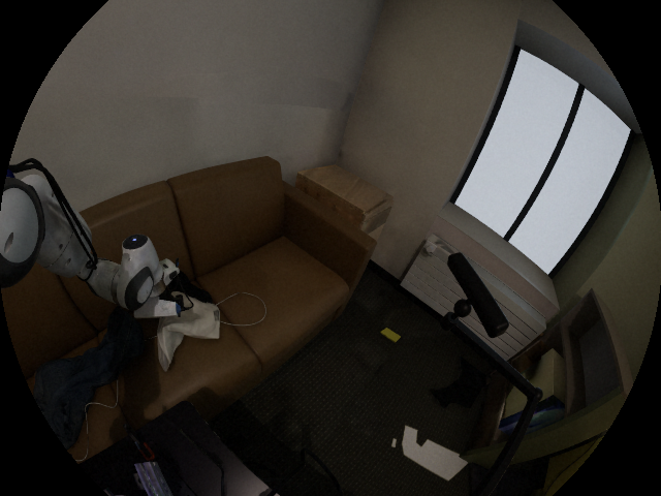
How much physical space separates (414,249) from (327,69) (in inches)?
54.07

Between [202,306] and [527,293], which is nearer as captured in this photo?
[202,306]

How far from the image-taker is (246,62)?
0.736m

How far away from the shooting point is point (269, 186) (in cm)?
111.4

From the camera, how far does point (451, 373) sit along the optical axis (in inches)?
52.69

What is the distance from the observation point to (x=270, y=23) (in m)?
0.653

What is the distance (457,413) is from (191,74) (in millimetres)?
2331

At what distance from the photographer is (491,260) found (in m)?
1.270

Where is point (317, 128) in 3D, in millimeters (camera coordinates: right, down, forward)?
(-85, -789, 1374)

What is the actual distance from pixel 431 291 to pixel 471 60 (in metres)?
1.565

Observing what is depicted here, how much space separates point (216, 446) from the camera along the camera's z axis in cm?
30.6

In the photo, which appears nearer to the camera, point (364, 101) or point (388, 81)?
point (388, 81)

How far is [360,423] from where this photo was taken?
39.40 inches

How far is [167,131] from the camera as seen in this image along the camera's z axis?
684 mm

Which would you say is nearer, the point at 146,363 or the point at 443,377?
the point at 146,363

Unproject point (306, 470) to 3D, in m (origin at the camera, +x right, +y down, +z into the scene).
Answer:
(-0.119, 1.091, 0.740)

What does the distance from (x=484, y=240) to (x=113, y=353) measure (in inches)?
80.62
